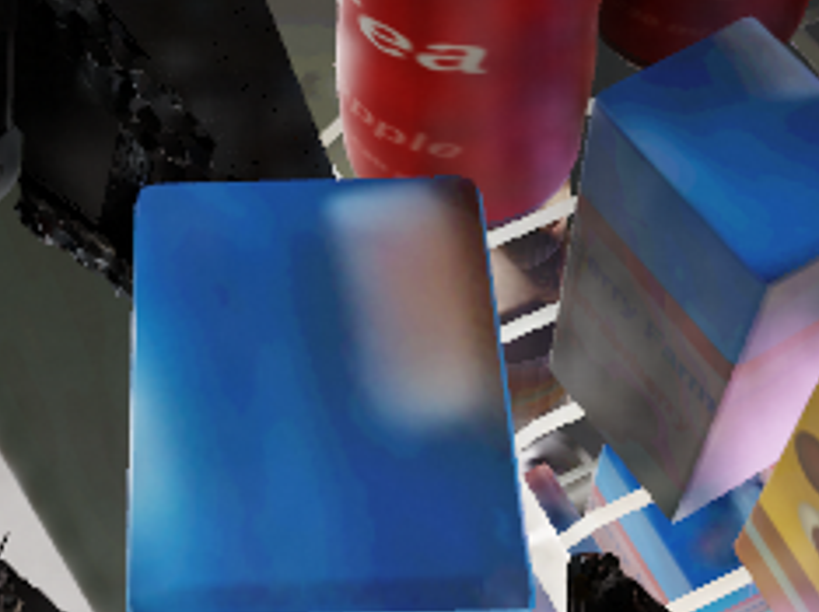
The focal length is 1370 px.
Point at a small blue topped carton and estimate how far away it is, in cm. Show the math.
Pixel: (295, 543)
Opposite edges: (130, 517), (524, 508)
Apparent size = sqrt((524 - 130)**2 + (517 - 508)**2) = 394 px
True size ~ 2.9 cm
Distance = focal length * true size / apparent size = 1370 * 2.9 / 394 = 10.1 cm
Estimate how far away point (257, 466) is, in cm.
10.1
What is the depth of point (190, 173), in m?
0.146
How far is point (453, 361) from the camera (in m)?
0.105
